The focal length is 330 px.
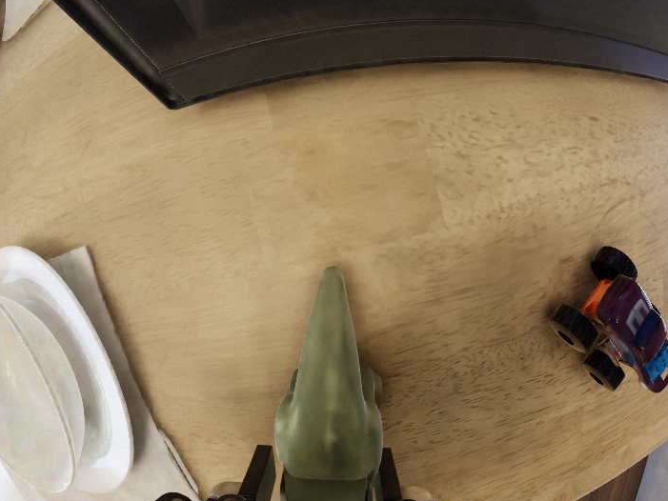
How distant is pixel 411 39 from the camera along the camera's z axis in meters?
0.10

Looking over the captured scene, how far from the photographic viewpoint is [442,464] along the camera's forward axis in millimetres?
155

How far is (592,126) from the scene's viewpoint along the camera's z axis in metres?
0.14

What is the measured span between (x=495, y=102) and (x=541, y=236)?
72 millimetres

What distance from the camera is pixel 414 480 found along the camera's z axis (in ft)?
0.51

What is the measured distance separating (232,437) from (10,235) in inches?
8.19

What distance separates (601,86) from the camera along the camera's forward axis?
141 mm

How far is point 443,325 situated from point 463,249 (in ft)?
0.12

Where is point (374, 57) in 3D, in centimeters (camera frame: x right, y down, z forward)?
(1.5, -7.5, 11.5)

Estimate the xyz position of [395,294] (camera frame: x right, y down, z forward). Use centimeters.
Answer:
(2.8, 2.0, 15.1)

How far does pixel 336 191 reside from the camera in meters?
0.15

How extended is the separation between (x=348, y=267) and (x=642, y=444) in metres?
0.28

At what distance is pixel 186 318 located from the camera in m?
0.15

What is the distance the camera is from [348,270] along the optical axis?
151 millimetres
